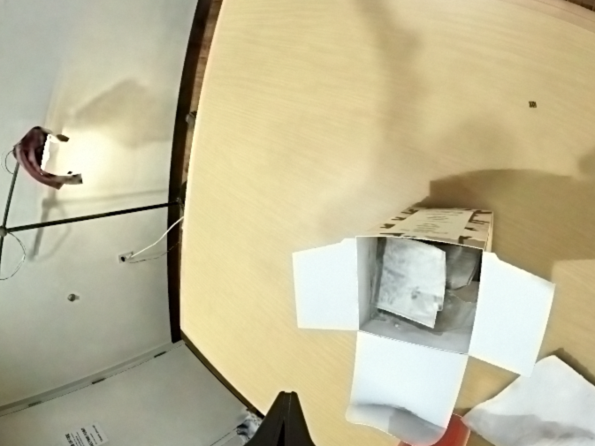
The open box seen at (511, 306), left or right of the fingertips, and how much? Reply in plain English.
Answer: The side-to-side move that centers the gripper on the open box seen at (511, 306) is 11.3 cm right.
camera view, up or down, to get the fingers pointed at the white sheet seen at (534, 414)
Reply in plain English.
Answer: To face the white sheet seen at (534, 414) head-on, the arm should shift in its camera frame down.
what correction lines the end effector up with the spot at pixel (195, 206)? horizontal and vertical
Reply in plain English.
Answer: The end effector points straight at the spot at pixel (195, 206) after shifting 18.7 cm left and 10.3 cm up.
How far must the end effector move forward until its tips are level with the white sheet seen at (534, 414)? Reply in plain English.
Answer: The forward distance from the fingertips along the gripper's axis to the white sheet seen at (534, 414) is 13.2 cm.
